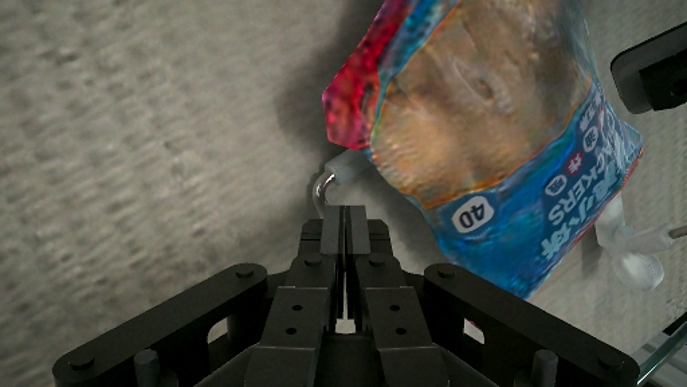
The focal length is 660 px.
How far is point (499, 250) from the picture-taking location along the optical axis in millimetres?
257

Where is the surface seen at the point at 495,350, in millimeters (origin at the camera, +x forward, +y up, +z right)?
(157, -37, 36)

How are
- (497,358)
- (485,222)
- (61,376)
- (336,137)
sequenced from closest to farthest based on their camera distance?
(61,376)
(497,358)
(336,137)
(485,222)

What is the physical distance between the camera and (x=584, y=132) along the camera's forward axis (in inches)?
9.56

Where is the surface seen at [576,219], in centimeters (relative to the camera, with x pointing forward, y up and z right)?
(26.9, -1.1, 9.5)

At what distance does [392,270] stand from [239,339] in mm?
45

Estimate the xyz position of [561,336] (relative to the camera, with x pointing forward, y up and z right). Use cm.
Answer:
(14.8, -3.2, 4.9)

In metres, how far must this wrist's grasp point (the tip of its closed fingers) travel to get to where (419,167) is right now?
0.04

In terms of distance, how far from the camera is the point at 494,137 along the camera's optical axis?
0.22 meters

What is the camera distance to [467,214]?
0.782 ft

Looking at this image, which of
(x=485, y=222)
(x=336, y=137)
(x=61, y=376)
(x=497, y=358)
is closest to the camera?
(x=61, y=376)

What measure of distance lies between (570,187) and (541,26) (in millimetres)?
64

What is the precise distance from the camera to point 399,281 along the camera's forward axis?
170 mm

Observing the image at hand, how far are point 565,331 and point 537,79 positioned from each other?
0.10 m

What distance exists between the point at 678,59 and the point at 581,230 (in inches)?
4.18

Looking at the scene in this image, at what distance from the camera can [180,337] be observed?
152 millimetres

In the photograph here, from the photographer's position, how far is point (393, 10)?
0.20 m

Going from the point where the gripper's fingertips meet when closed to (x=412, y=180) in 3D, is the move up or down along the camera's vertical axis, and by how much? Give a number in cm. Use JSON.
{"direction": "up", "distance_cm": 2.0}

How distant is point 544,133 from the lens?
0.23m

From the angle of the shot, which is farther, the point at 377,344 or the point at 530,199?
the point at 530,199

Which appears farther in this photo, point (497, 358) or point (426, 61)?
point (426, 61)

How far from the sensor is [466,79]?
21.3 cm

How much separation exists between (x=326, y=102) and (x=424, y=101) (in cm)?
3.4

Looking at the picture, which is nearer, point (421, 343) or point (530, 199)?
point (421, 343)

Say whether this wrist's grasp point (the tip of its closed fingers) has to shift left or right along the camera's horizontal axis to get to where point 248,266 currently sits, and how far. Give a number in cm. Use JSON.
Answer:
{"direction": "left", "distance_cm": 2.6}

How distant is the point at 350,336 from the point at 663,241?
0.21m

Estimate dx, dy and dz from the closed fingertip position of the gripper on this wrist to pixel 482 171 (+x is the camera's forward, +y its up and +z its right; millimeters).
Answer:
(11, 23, 48)
